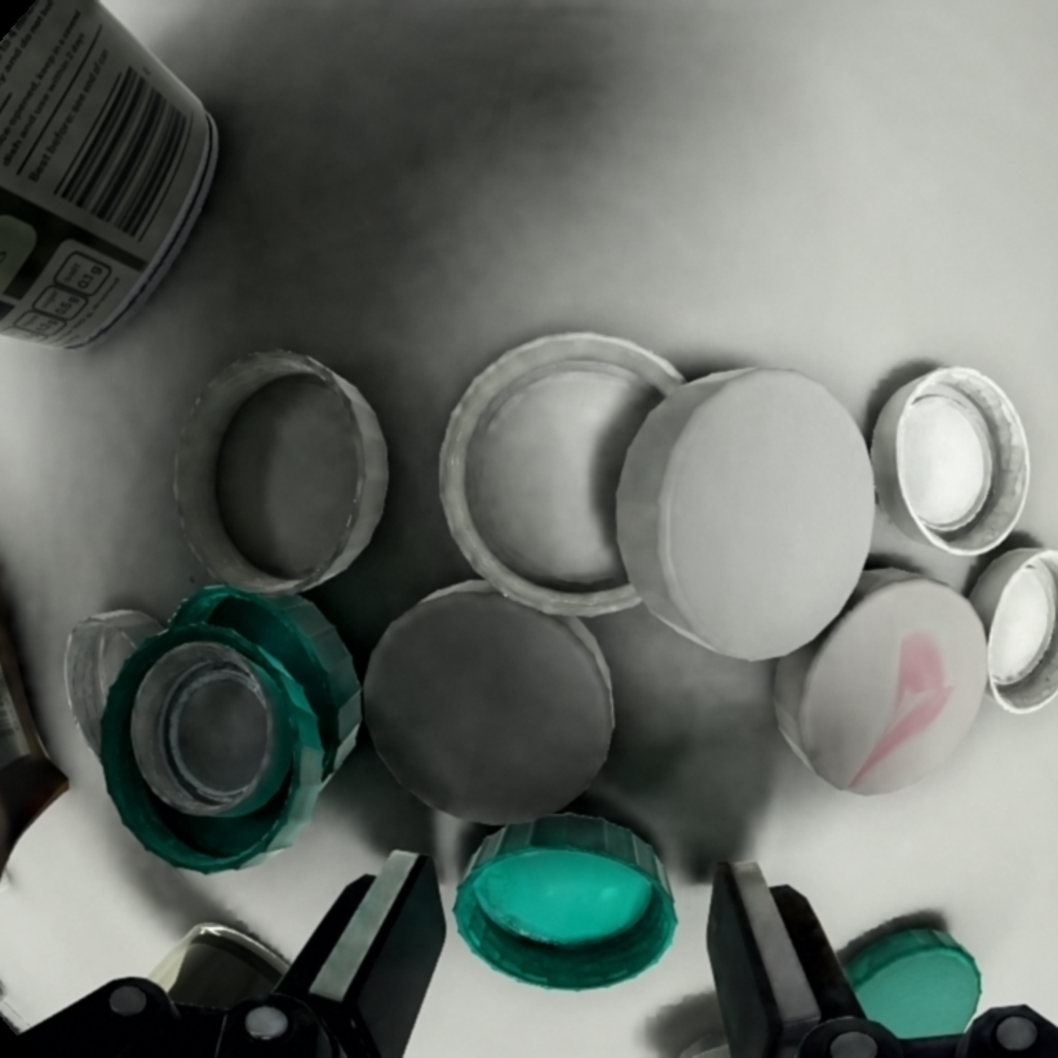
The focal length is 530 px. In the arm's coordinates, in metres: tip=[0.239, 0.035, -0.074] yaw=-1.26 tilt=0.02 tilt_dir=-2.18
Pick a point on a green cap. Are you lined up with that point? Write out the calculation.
Green cap: pixel (555, 934)
Spot straight below the gripper: (572, 872)
Gap right in the picture ≈ -0.004 m
Gap up in the picture ≈ -0.019 m
Picture right, in the arm's axes = (cos(yaw), sin(yaw)) = (cos(-1.26), sin(-1.26)) = (0.306, -0.952)
Picture up, in the arm's axes = (-sin(yaw), cos(yaw)) = (0.952, 0.306)
Move = gap right × picture right + gap up × picture up = -0.004 × (0.306, -0.952) + (-0.019) × (0.952, 0.306) = (-0.019, -0.002) m
Goal = tip + move = (0.239, 0.035) + (-0.019, -0.002) = (0.220, 0.033) m
Distance to move = √((-0.019)² + (-0.002)²) = 0.019 m
Lined up (within 0.02 m)? 0.019 < 0.02, so yes
